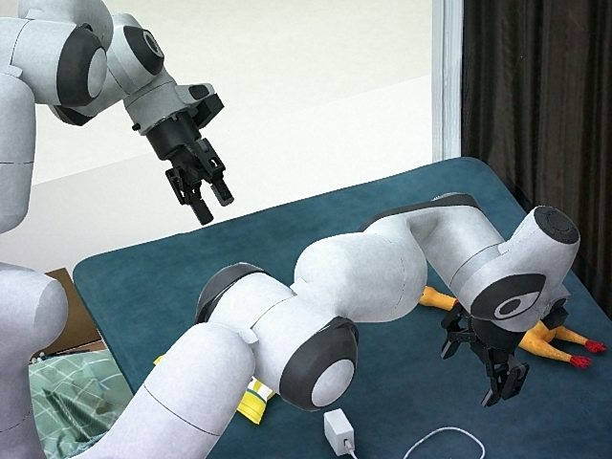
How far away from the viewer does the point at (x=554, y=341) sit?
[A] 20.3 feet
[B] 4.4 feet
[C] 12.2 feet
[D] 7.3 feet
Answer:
[C] 12.2 feet
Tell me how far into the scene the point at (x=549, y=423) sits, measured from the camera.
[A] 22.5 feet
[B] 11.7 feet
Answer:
[B] 11.7 feet
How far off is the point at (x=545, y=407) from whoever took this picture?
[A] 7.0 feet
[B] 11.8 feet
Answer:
[B] 11.8 feet
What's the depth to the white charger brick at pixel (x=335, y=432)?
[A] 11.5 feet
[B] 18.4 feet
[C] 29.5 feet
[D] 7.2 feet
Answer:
[A] 11.5 feet
